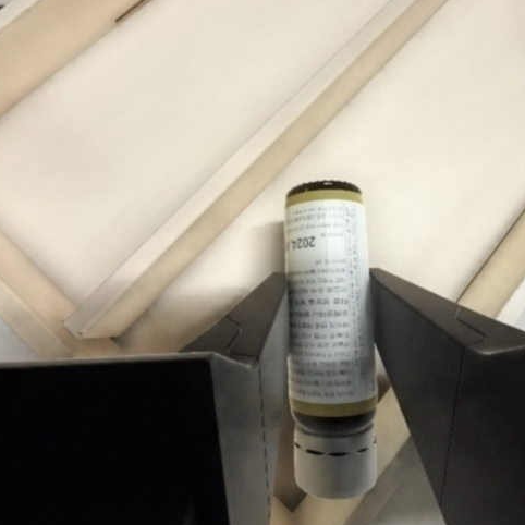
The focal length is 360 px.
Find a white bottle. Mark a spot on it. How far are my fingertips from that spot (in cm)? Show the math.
Where the fingertips would meet: at (319, 288), depth: about 11.0 cm
White bottle: at (320, 322), depth: about 9.1 cm
Forward = object depth - fingertip depth = 9.1 - 11.0 = -1.9 cm
Right of the fingertips: about -0.1 cm
Down from the fingertips: about 0.6 cm
Total distance = sqrt(forward^2 + right^2 + down^2) = sqrt((-1.9)^2 + (-0.1)^2 + 0.6^2) = 2.0 cm
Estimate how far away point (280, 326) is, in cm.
8.1
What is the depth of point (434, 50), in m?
0.155
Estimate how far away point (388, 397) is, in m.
0.121
